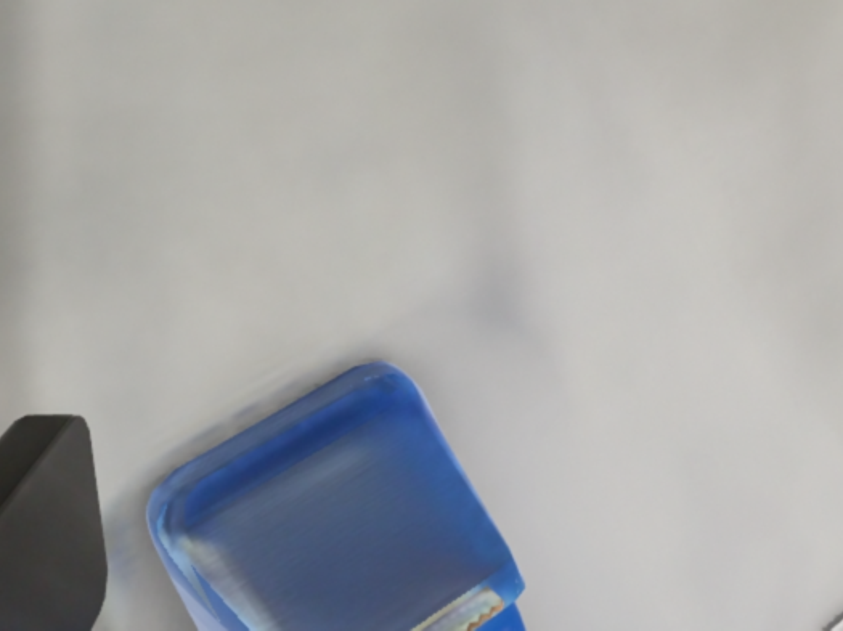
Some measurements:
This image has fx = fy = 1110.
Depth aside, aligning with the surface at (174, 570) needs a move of 7.3 centimetres left and 8.3 centimetres down.
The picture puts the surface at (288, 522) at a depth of 24.1 centimetres.
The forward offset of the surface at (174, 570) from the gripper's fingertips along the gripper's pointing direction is 10.2 centimetres.
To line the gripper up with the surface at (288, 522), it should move 4.6 centimetres left and 6.9 centimetres down.
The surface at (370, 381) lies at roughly 27.0 centimetres from the camera.
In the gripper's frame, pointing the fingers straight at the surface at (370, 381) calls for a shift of 3.2 centimetres left and 5.2 centimetres down.
